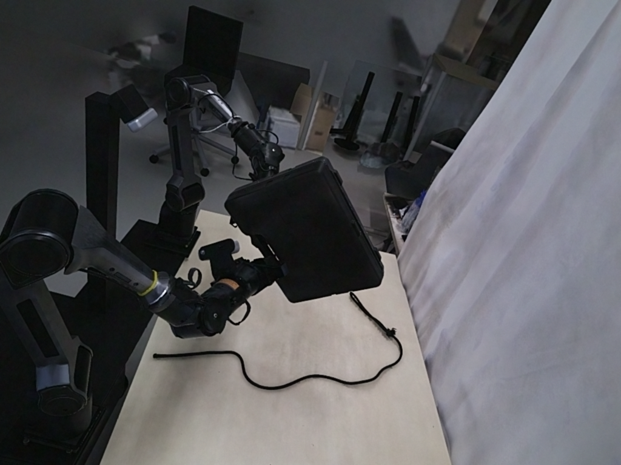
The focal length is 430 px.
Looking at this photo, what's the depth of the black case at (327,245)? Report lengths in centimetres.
About 78.1 cm.
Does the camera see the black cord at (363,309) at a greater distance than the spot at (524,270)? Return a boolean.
true
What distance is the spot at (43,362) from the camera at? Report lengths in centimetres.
Maybe 59.9 cm.
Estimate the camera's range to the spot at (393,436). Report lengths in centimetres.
I'd say 94.5 cm.
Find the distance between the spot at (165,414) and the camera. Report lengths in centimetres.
Maybe 84.2 cm.
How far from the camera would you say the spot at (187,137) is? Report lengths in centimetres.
Close to 108.6 cm.
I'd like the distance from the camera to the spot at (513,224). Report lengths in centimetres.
About 95.3 cm.
